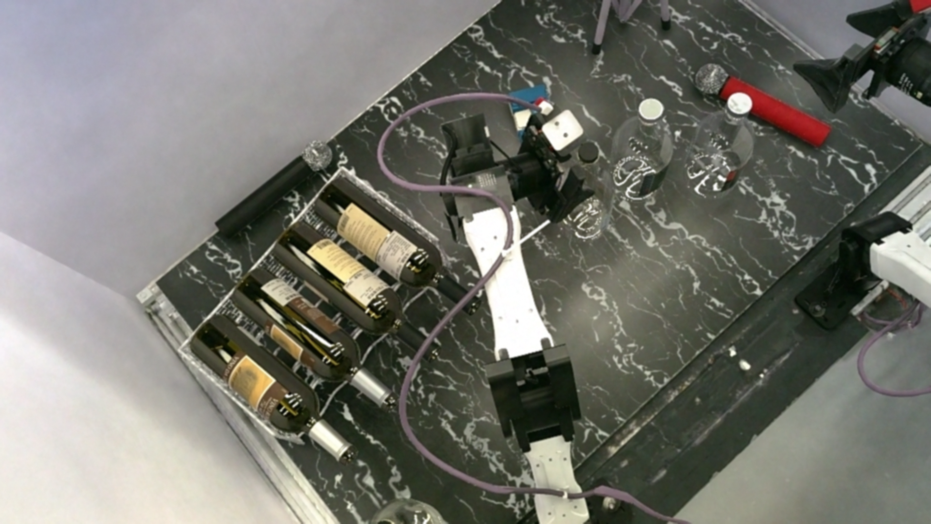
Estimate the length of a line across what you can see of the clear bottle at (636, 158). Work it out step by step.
Physical size ≈ 8.8 cm
Endpoints: (611, 154), (668, 163)
Apparent size = √((668 - 611)² + (163 - 154)²) = 58 px
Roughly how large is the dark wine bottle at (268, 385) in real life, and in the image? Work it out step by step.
Physical size ≈ 29.6 cm
Endpoints: (200, 325), (353, 460)
Apparent size = √((353 - 200)² + (460 - 325)²) = 204 px
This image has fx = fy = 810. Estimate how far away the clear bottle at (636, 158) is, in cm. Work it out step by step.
Distance = focal length · physical size / apparent size = 810 · 8.8 / 58 = 122.9 cm
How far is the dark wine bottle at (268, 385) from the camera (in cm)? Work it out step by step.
Distance = focal length · physical size / apparent size = 810 · 29.6 / 204 = 117.5 cm
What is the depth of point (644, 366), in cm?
126.4
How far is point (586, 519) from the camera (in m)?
1.043
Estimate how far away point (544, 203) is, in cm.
108.5
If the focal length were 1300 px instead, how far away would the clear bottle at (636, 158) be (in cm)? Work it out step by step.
Distance = focal length · physical size / apparent size = 1300 · 8.8 / 58 = 197.2 cm
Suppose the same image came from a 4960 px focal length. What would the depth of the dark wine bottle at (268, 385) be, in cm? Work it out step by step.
Distance = focal length · physical size / apparent size = 4960 · 29.6 / 204 = 719.7 cm
